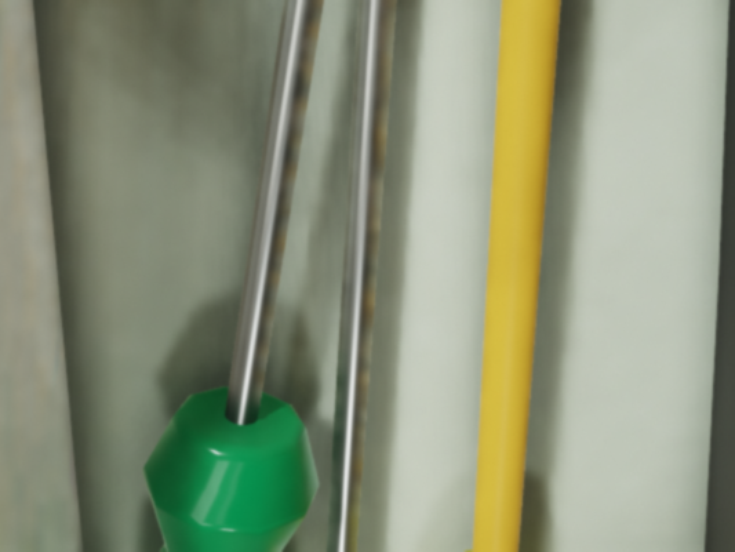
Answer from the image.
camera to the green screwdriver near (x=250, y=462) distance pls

From the lens, the green screwdriver near (x=250, y=462) is about 12.1 cm away.

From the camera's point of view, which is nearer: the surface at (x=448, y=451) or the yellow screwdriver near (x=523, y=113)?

Measured from the camera, the closer of the surface at (x=448, y=451) and the yellow screwdriver near (x=523, y=113) is the yellow screwdriver near (x=523, y=113).

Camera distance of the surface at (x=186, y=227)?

From the lens, the surface at (x=186, y=227) is about 12.7 cm away.

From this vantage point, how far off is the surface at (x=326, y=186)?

Looking through the camera, the surface at (x=326, y=186) is about 12.7 cm away.

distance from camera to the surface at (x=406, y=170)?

Judging by eye, the surface at (x=406, y=170) is 12.7 cm from the camera.

